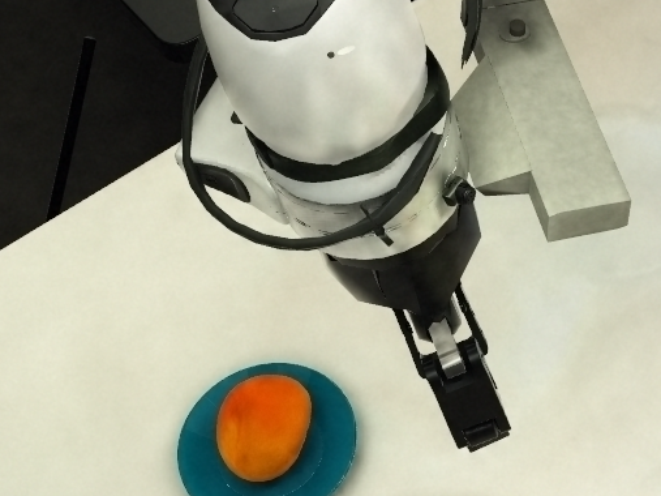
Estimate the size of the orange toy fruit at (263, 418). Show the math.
Physical span ≈ 5.8 cm
Endpoints: (244, 478), (278, 376)
Span in the image = √((278 − 244)² + (478 − 376)²) = 108 px
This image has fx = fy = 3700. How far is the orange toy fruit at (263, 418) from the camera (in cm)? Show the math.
Distance = focal length × physical span / span in the image = 3700 × 5.8 / 108 = 198.7 cm
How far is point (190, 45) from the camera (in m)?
2.19
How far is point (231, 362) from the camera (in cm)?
200.7
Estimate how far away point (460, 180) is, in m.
1.62
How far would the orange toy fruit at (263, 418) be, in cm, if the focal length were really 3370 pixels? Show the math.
Distance = focal length × physical span / span in the image = 3370 × 5.8 / 108 = 181.0 cm
